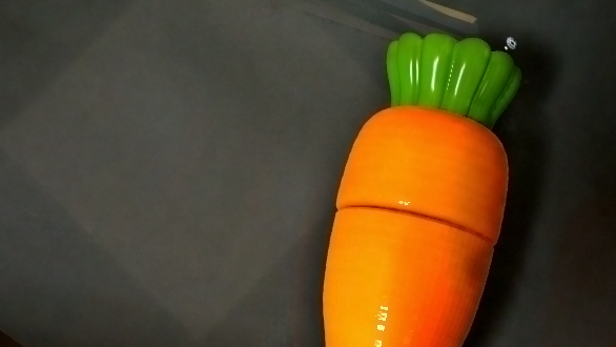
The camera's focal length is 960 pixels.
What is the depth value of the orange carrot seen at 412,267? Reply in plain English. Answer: Looking through the camera, the orange carrot seen at 412,267 is about 19.4 cm away.
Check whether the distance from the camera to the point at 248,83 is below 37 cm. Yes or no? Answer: Yes
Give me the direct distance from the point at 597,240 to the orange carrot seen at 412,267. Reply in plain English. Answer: The orange carrot seen at 412,267 lies at a distance from the point at 597,240 of about 4.2 cm.
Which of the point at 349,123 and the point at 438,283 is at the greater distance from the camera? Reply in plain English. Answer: Of the point at 349,123 and the point at 438,283, the more distant from the viewpoint is the point at 349,123.
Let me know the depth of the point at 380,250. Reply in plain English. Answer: The point at 380,250 has a depth from the camera of 19.6 cm.
